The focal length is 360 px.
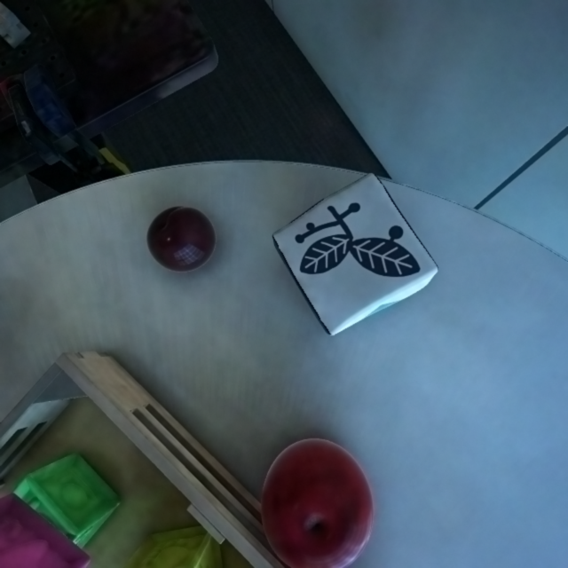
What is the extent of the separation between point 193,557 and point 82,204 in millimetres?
300

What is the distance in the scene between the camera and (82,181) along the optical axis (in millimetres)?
425

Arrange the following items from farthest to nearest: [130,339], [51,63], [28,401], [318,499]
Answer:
1. [51,63]
2. [130,339]
3. [28,401]
4. [318,499]

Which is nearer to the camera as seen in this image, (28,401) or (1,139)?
(28,401)

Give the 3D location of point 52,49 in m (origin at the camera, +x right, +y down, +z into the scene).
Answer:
(-0.254, -0.258, 0.400)

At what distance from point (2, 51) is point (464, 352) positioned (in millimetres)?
566

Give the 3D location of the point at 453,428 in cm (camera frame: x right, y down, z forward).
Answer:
(13.1, 11.1, 28.0)

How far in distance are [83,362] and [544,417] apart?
347 mm

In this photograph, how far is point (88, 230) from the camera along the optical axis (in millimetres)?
332

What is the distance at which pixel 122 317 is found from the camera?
0.316 metres

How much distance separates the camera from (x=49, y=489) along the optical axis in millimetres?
249

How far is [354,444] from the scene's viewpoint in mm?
284

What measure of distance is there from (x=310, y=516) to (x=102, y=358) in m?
0.196

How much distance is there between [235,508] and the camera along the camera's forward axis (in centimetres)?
25.1

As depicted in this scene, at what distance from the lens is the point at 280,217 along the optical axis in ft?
1.045

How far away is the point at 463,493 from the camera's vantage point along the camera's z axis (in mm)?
272

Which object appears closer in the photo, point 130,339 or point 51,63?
point 130,339

